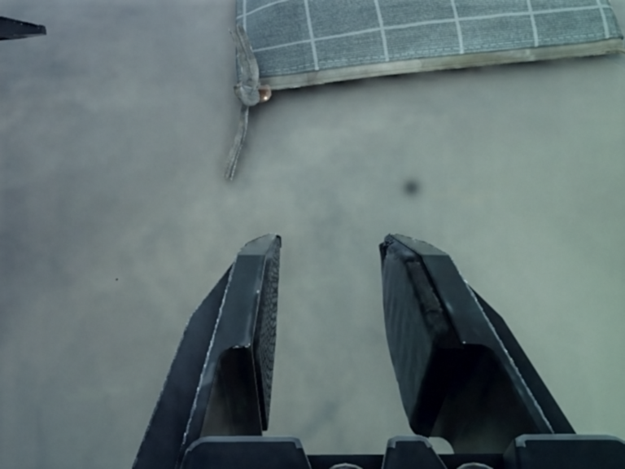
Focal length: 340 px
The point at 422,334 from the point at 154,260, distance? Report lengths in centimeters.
~13.8 centimeters

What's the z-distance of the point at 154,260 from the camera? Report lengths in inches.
Looks like 6.4 inches.

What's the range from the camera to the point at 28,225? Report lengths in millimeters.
Estimated at 172 millimeters.

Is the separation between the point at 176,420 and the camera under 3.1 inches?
Yes

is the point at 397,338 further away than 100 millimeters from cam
No

